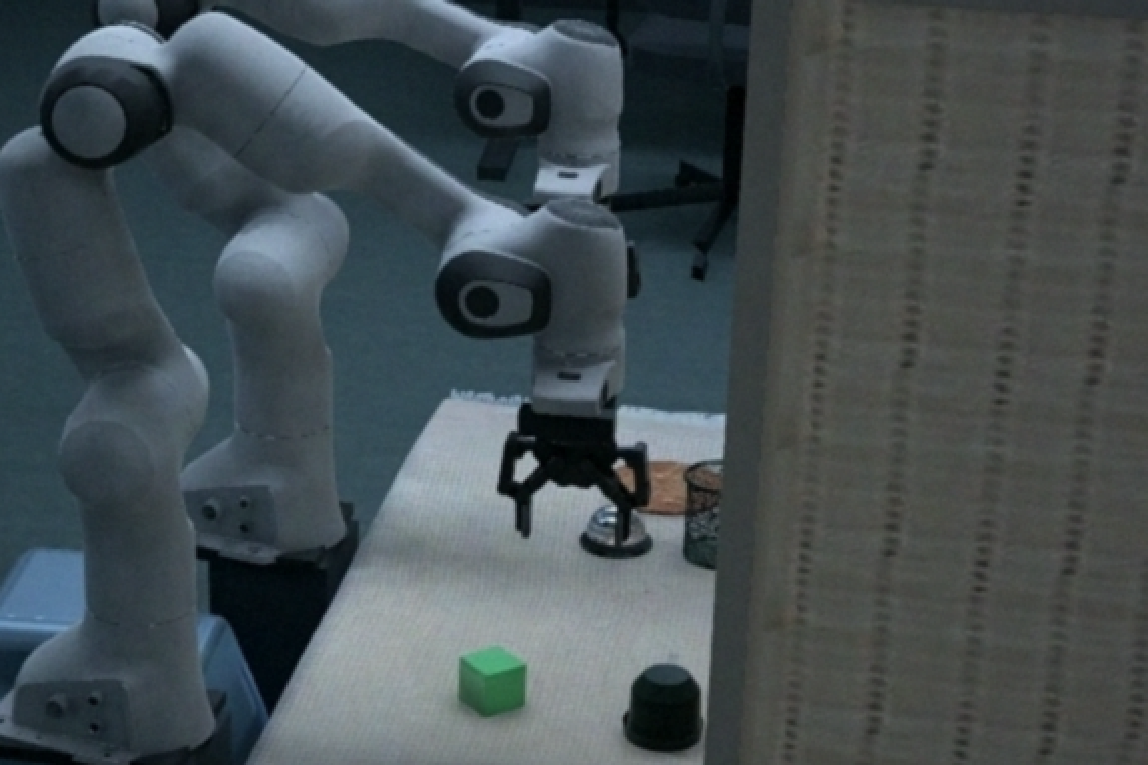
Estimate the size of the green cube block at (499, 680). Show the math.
True span ≈ 6.9 cm
Opposite edges: (459, 679), (524, 682)
Apparent span = √((524 - 459)² + (682 - 679)²) = 65 px
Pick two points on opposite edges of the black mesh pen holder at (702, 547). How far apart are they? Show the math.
True span ≈ 12.7 cm
Opposite edges: (703, 460), (703, 568)
Apparent span = 568 - 460 = 108 px
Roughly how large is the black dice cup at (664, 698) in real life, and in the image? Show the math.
True span ≈ 7.9 cm
Opposite edges: (664, 663), (664, 738)
Apparent span = 738 - 663 = 75 px
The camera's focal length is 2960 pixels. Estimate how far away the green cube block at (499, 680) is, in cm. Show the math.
Distance = focal length · true span / apparent span = 2960 · 6.9 / 65 = 314.2 cm
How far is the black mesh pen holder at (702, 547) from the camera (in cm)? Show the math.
Distance = focal length · true span / apparent span = 2960 · 12.7 / 108 = 348.1 cm
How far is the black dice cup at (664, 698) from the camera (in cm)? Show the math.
Distance = focal length · true span / apparent span = 2960 · 7.9 / 75 = 311.8 cm
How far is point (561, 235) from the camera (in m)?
2.73
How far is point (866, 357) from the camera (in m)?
2.21
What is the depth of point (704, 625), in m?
3.26
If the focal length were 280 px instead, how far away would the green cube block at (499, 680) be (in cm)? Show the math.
Distance = focal length · true span / apparent span = 280 · 6.9 / 65 = 29.7 cm
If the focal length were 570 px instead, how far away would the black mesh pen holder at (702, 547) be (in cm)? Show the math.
Distance = focal length · true span / apparent span = 570 · 12.7 / 108 = 67.0 cm
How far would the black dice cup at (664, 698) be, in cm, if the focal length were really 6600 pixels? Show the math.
Distance = focal length · true span / apparent span = 6600 · 7.9 / 75 = 695.2 cm
